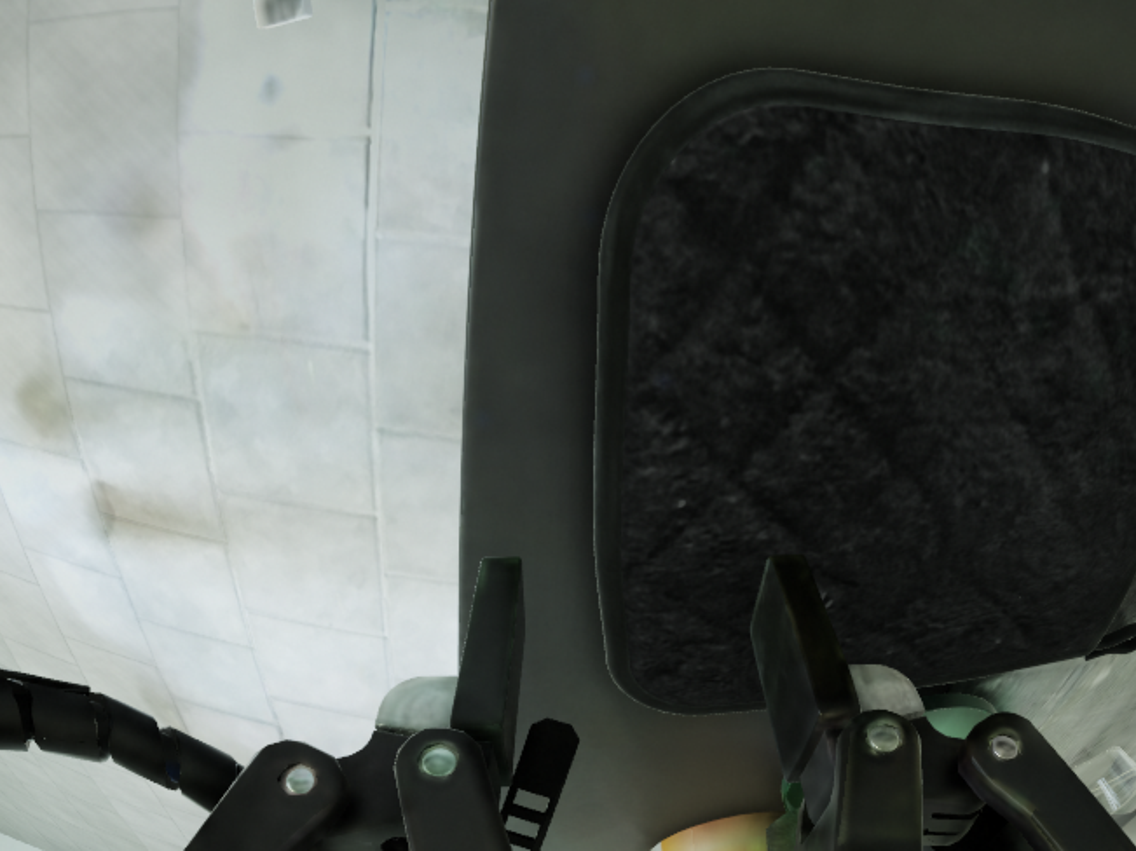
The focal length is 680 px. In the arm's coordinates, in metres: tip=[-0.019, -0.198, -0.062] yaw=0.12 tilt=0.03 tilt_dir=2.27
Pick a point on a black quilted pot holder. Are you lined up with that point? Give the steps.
Black quilted pot holder: at (1042, 313)
Going straight down, the gripper lands at: (623, 501)
Gap right in the image ≈ 0.091 m
Gap up in the image ≈ 0.048 m
Image right, in the arm's axes = (cos(yaw), sin(yaw)) = (cos(0.12), sin(0.12)) = (0.993, 0.120)
Image up, in the arm's axes = (-sin(yaw), cos(yaw)) = (-0.120, 0.993)
Move = gap right · image right + gap up · image up = 0.091 · (0.993, 0.120) + 0.048 · (-0.120, 0.993) = (0.085, 0.059) m
Goal = tip + move = (-0.019, -0.198) + (0.085, 0.059) = (0.066, -0.139) m
Length of the move = √(0.085² + 0.059²) = 0.103 m
Lined up (within 0.02 m)? 0.103 ≥ 0.02, so no
